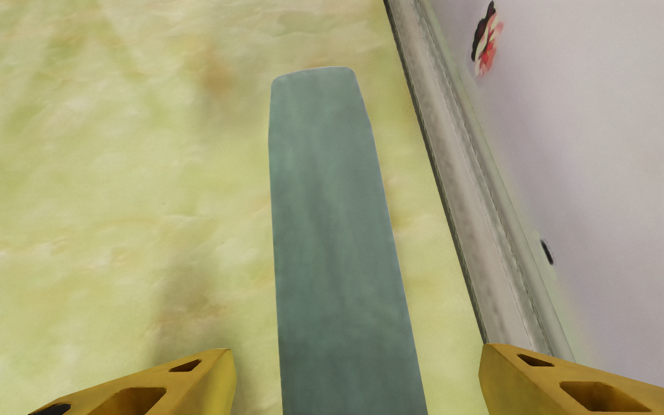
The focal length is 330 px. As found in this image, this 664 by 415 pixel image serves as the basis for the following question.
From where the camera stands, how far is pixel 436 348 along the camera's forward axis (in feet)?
0.411

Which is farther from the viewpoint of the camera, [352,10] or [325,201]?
[352,10]

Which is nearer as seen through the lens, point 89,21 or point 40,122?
point 40,122

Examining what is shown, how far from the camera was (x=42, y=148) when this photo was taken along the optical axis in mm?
184

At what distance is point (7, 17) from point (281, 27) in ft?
0.691

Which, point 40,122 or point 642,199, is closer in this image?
point 642,199

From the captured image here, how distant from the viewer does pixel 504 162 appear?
0.754 ft

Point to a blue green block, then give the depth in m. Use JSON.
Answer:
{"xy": [333, 147], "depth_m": 0.091}

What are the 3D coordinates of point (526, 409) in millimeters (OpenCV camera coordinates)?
(40, 42, 69)

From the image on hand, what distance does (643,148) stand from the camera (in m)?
0.131

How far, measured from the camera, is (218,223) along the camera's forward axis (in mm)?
156

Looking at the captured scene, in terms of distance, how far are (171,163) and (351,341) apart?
0.474ft

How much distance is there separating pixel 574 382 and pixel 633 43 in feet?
0.451

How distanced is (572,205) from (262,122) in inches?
6.64

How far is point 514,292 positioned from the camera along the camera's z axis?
19.4 cm

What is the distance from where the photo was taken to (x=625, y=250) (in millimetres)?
143

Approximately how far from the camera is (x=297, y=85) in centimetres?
10.1

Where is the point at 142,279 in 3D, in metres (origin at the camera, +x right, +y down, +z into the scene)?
(-0.081, 0.031, 0.144)
